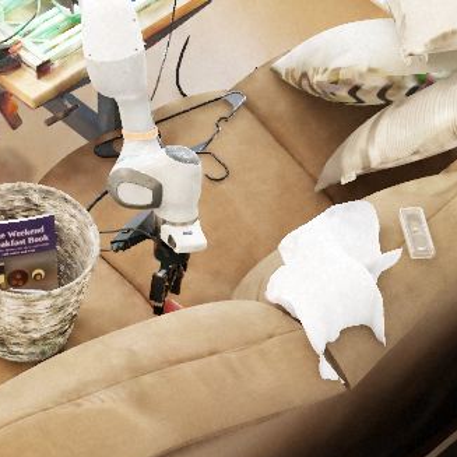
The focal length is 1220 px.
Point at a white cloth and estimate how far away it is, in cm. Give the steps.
Position in the image: (347, 248)
Endpoints: (301, 226), (385, 344)
Size in pixels = sqrt((385 - 301)^2 + (344 - 226)^2) = 145 px
True size ≈ 27.3 cm
Depth = focal length * true size / size in pixels = 1220 * 27.3 / 145 = 229.7 cm
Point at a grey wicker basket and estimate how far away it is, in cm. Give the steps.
Position in the image: (2, 326)
Endpoints: (4, 183), (60, 349)
Size in pixels = sqrt((60 - 4)^2 + (349 - 183)^2) = 175 px
True size ≈ 34.6 cm
Depth = focal length * true size / size in pixels = 1220 * 34.6 / 175 = 241.2 cm
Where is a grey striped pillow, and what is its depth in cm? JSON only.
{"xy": [447, 111], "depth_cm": 260.7}
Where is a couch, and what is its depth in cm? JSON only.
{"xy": [44, 425], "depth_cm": 183.0}
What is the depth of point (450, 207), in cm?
228.0
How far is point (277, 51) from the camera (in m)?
3.806
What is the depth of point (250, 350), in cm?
204.6
